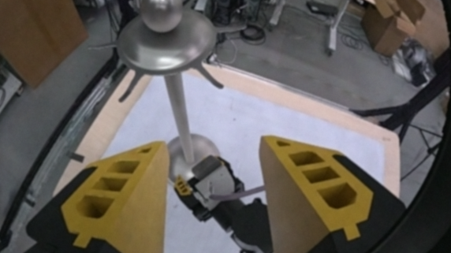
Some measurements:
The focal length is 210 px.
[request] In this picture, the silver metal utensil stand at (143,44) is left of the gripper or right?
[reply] left
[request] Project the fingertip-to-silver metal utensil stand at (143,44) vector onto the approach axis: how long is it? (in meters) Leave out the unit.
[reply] 0.082
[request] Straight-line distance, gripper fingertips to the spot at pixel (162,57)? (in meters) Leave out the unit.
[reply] 0.082
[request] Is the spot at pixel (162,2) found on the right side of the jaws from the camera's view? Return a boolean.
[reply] False
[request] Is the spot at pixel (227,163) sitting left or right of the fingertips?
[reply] right
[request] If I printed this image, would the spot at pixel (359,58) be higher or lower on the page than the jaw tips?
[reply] Higher
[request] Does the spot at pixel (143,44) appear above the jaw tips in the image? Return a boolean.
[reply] True
